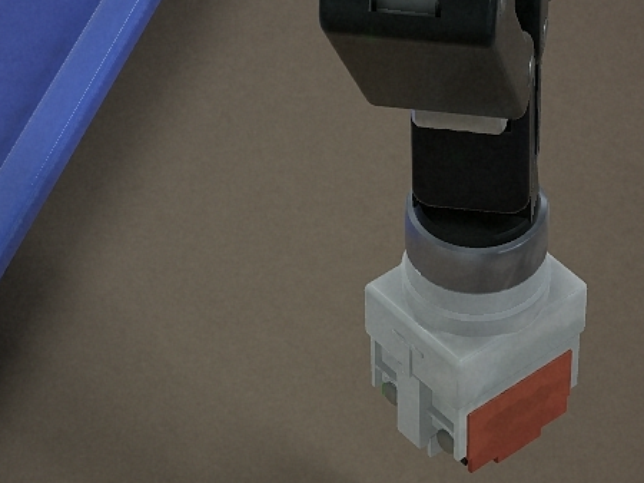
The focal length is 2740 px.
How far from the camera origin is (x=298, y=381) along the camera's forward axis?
0.64 metres

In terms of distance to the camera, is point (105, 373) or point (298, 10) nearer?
point (105, 373)

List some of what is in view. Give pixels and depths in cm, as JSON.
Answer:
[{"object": "white switch", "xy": [483, 278], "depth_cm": 51.5}]

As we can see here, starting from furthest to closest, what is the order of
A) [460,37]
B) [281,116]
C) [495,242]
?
[281,116]
[495,242]
[460,37]

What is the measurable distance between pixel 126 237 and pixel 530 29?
22.8 cm

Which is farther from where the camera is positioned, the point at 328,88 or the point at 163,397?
the point at 328,88

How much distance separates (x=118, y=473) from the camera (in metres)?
0.62

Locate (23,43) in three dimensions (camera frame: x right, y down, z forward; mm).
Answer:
(-80, -53, 730)

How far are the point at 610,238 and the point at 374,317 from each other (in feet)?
0.48

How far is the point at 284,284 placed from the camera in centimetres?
66.5

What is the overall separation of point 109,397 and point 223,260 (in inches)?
2.05

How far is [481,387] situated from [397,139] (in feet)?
0.59

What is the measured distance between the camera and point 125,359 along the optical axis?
2.127ft

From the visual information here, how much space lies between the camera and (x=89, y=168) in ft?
2.29

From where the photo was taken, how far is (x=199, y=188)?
0.69m

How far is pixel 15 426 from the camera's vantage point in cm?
63.4

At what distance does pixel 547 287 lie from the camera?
0.53 metres

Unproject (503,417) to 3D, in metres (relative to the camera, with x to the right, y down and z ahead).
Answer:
(0.036, 0.035, 0.543)
